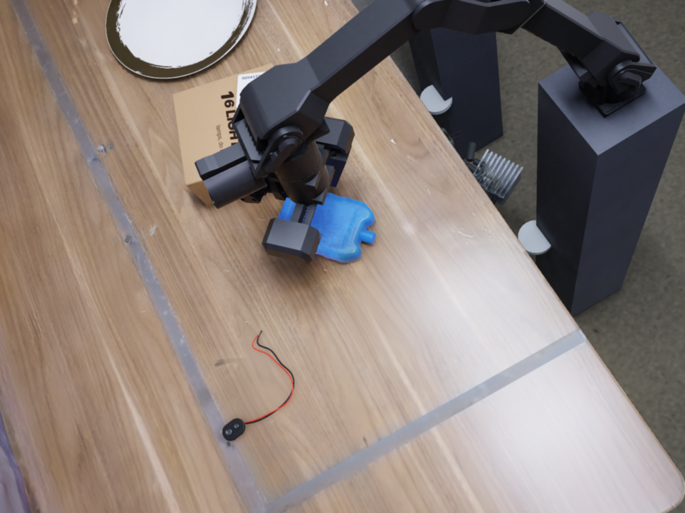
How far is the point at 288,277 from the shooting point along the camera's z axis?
3.527ft

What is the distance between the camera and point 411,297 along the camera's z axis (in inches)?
40.36

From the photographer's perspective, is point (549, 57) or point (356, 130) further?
point (549, 57)

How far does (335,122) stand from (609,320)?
1.104 m

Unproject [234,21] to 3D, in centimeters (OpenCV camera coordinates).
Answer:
(-17.3, -37.6, 123.9)

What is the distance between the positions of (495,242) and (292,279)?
279 millimetres

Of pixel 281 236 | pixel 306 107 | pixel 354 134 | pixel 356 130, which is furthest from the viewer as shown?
pixel 356 130

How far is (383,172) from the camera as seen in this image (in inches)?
43.15

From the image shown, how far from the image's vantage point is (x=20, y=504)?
1.027m

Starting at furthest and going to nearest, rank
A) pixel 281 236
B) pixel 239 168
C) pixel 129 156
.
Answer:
pixel 129 156 > pixel 281 236 > pixel 239 168

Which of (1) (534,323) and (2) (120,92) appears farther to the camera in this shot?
(2) (120,92)

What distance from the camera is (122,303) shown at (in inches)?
44.11

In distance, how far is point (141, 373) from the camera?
3.532ft

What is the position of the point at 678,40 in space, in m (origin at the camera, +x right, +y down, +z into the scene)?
(0.867, -0.559, 2.004)

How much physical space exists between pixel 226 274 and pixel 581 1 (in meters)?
1.479

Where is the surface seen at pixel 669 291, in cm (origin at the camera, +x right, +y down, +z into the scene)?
(75.7, 8.1, 180.0)

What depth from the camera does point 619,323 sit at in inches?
70.92

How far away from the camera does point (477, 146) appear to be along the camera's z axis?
2001mm

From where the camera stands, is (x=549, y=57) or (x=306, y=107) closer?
(x=306, y=107)

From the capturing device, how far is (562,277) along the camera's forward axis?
1.640 m

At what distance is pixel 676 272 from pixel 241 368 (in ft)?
3.927

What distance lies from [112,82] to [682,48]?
1.468 m

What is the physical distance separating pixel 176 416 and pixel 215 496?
0.120 meters
